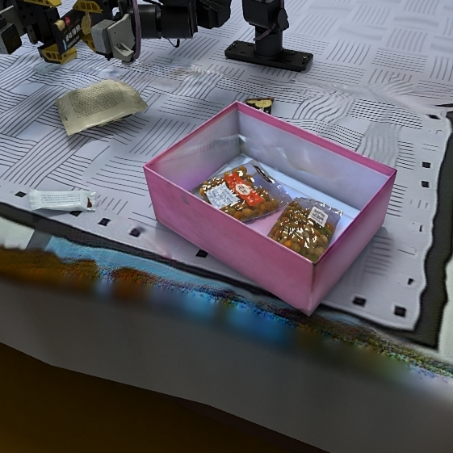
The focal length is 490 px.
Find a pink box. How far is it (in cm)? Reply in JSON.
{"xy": [239, 249], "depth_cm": 63.2}
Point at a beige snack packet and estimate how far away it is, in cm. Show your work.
Location: (102, 110)
Edges: (59, 116), (138, 92)
Apparent size = √((138 - 59)² + (116 - 92)²) = 83 px
Real size ≈ 15.5 cm
Distance from the camera = focal length × real size / apparent size = 490 × 15.5 / 83 = 91.5 cm
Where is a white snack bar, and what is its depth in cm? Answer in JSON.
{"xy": [68, 203], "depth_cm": 76.2}
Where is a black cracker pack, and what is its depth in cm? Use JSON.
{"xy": [67, 33], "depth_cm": 81.8}
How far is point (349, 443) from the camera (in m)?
0.74
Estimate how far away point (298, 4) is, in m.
1.38
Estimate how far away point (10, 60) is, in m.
1.12
